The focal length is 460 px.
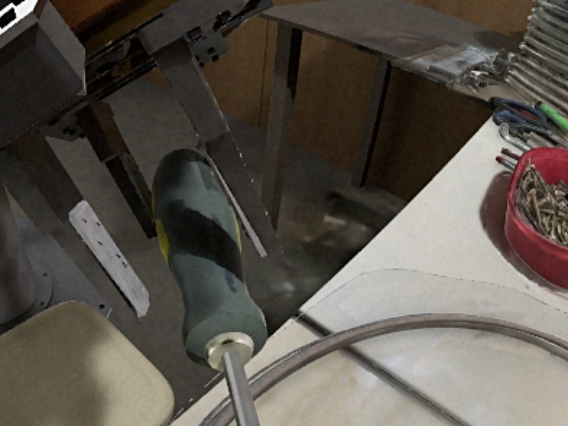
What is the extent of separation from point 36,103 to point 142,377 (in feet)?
2.088

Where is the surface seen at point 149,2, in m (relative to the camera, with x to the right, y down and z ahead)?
(-0.029, -0.050, 0.097)

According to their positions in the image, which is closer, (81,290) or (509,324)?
(509,324)

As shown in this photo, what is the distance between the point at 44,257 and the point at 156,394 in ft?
1.742

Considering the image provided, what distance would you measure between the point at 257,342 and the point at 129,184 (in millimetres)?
99

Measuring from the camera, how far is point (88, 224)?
0.126 m

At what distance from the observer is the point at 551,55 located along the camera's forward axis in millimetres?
726

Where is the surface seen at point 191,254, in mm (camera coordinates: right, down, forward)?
(-30, 14, 149)

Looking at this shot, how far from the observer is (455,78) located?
815mm

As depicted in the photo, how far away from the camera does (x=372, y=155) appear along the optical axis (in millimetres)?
1956

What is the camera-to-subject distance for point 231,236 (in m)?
0.162

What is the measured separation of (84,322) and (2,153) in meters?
0.665

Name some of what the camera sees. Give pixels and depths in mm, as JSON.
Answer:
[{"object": "green yellow screwdriver", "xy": [218, 301], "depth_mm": 128}, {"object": "red bin", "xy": [518, 233], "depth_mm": 389}]

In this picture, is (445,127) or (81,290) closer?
(81,290)

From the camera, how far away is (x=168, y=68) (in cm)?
10.7

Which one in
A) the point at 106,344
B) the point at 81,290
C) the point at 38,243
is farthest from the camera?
the point at 38,243

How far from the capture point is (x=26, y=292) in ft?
2.644

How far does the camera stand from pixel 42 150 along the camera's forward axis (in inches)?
4.87
